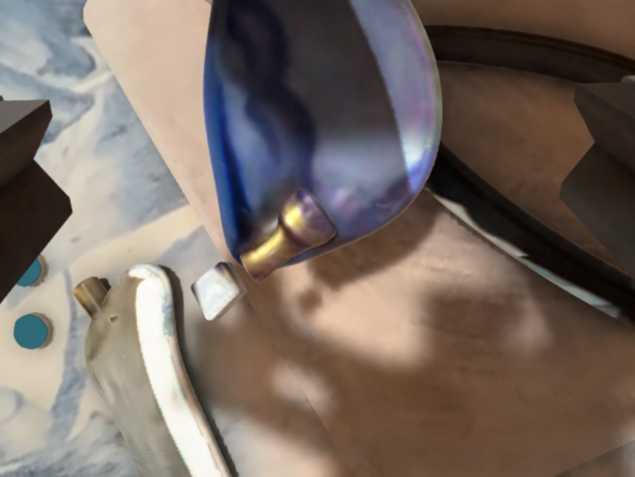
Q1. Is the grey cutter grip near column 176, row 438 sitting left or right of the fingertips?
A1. left

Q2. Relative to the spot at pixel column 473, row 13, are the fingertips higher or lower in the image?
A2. lower

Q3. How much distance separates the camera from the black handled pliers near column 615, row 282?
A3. 21cm

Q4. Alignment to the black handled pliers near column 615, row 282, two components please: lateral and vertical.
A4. 10cm right / 7cm down

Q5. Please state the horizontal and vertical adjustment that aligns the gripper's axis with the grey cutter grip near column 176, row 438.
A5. 5cm left / 14cm down

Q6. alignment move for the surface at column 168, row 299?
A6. 5cm left / 9cm down

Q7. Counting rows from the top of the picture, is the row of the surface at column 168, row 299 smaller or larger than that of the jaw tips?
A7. larger

